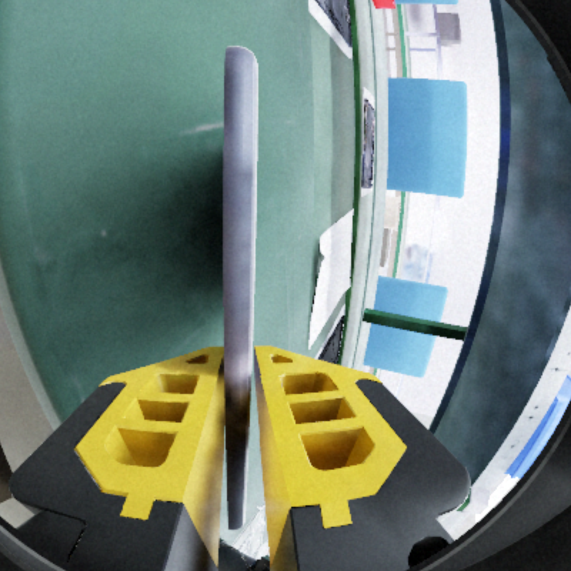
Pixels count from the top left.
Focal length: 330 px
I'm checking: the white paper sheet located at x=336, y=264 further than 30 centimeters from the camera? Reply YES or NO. YES
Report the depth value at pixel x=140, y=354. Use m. 0.200
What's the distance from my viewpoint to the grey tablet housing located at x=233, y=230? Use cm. 6.0
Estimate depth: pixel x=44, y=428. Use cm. 78.1
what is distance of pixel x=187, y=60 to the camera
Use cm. 17.5
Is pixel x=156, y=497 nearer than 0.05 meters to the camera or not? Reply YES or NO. YES
